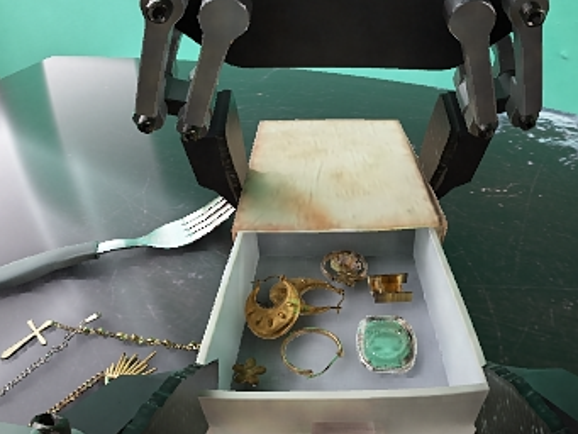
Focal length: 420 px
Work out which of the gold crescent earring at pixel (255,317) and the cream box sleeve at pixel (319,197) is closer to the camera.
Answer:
When the gold crescent earring at pixel (255,317) and the cream box sleeve at pixel (319,197) are compared by distance to the camera, the closer is the gold crescent earring.
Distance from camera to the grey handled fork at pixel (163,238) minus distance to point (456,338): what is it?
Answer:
The grey handled fork at pixel (163,238) is farther from the camera than point (456,338) by 10.9 cm.
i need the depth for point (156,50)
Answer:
Point (156,50) sits 8.5 cm from the camera.
